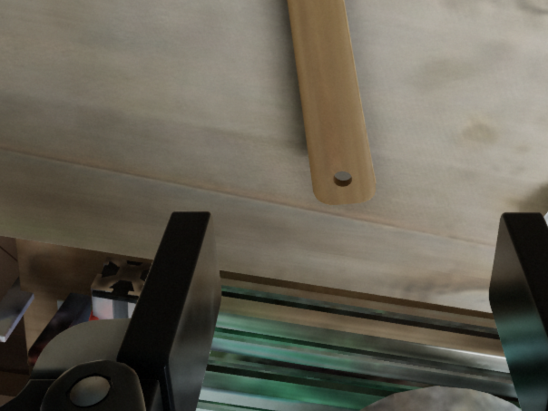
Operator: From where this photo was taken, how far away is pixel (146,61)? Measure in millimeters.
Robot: 319 mm.
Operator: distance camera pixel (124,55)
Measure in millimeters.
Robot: 319 mm.
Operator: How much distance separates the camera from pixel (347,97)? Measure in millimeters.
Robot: 288 mm.
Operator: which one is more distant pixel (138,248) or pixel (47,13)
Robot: Pixel (138,248).
